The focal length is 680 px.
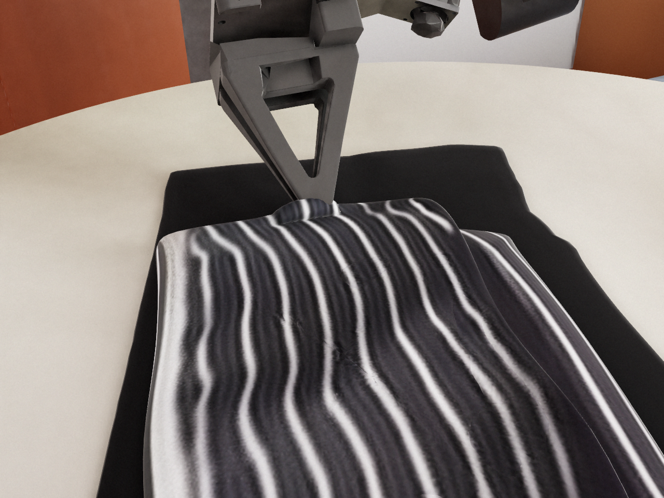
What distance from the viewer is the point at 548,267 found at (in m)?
0.349

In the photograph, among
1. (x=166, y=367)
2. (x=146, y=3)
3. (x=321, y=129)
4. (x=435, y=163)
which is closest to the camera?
(x=166, y=367)

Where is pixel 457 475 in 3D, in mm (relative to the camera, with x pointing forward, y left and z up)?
(211, -39, -71)

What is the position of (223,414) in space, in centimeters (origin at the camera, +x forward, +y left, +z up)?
(23.4, 3.8, -5.7)

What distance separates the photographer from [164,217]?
0.403 meters

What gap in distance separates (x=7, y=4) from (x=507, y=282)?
64.94 inches

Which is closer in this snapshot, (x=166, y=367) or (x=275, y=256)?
(x=166, y=367)

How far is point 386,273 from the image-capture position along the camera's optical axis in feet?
1.002

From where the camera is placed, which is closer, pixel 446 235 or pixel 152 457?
pixel 152 457

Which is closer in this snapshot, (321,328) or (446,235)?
(321,328)

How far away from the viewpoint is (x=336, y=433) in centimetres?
22.6

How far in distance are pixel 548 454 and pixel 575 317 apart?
113 mm

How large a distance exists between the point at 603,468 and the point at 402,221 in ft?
0.532

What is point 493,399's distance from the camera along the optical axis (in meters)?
0.238

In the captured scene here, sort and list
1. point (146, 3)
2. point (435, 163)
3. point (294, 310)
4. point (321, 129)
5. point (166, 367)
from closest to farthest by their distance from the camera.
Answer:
point (166, 367), point (294, 310), point (321, 129), point (435, 163), point (146, 3)

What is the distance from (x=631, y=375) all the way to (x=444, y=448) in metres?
0.110

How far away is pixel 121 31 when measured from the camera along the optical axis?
172.8 cm

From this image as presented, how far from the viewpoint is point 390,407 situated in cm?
23.5

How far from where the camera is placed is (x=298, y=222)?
1.122ft

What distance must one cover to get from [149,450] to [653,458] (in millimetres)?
165

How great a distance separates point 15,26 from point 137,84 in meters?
0.319

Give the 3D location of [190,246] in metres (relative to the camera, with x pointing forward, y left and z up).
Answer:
(0.325, 0.068, 0.001)

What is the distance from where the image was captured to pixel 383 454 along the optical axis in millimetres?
219
